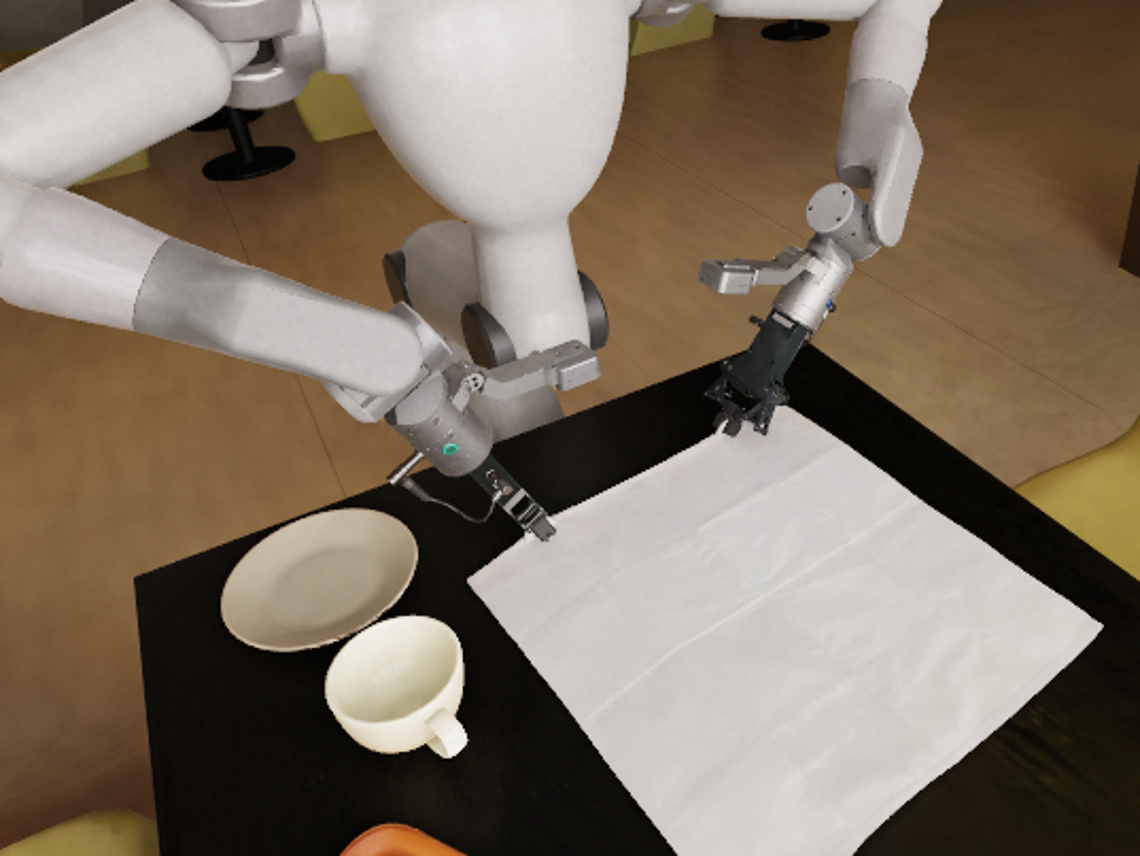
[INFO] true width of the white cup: 10 cm
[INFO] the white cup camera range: 75 cm
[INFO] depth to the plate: 88 cm
